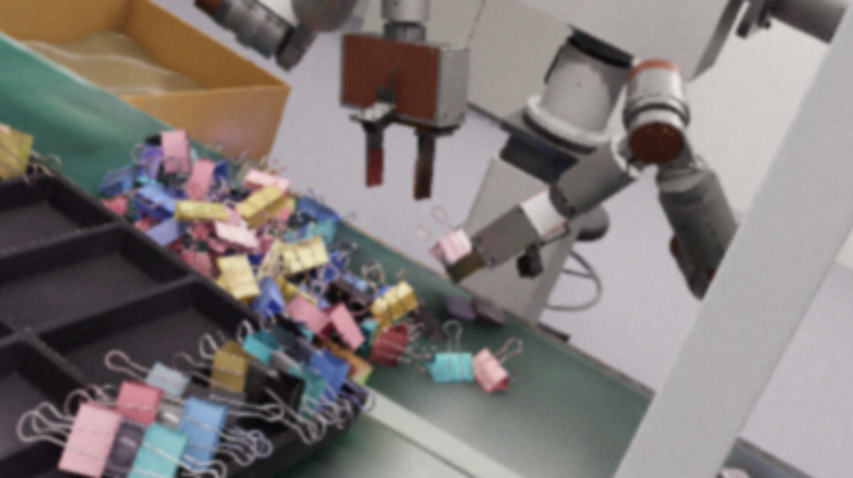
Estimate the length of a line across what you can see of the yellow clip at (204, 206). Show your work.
Real span ≈ 5.1 cm
Edges: (174, 210), (221, 205)
Apparent span = √((221 - 174)² + (210 - 205)²) = 47 px
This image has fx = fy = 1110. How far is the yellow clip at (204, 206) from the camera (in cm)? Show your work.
Distance from the camera = focal length · real span / apparent span = 1110 · 5.1 / 47 = 120.4 cm
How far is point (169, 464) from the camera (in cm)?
86.1
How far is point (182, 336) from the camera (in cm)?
110.8
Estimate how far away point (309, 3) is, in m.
1.273
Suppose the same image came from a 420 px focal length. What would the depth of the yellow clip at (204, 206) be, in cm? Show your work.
Distance from the camera = focal length · real span / apparent span = 420 · 5.1 / 47 = 45.6 cm
